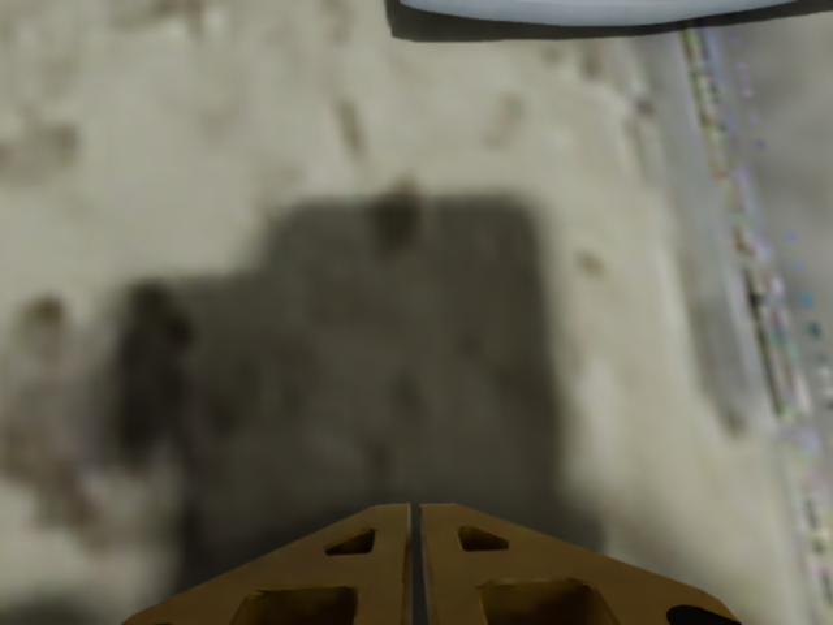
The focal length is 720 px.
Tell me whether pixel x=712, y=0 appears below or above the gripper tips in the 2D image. Pixel x=712, y=0 appears above the gripper tips in the 2D image.
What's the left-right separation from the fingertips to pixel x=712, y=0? Maybe 1.9 inches to the right.
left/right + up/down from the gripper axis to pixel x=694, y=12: 1.8 inches to the right and 2.2 inches up, then it's aligned.
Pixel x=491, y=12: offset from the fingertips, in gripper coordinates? In the gripper's frame, the offset from the fingertips to pixel x=491, y=12 is 0.5 inches to the right, 2.2 inches up and 1.9 inches forward.
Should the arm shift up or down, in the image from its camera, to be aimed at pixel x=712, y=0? It has to go up to point at pixel x=712, y=0.
